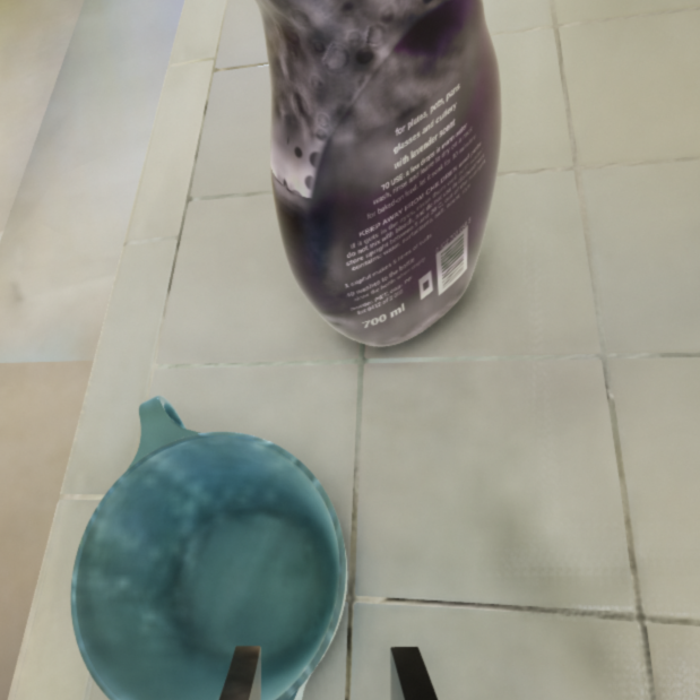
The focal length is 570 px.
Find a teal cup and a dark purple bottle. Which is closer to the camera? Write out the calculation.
Teal cup: pixel (215, 541), depth ~ 25.6 cm
Dark purple bottle: pixel (411, 7), depth ~ 13.5 cm
Depths: 13.5 < 25.6
Closer to the camera: dark purple bottle
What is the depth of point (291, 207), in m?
0.188
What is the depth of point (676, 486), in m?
0.234
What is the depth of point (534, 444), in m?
0.252
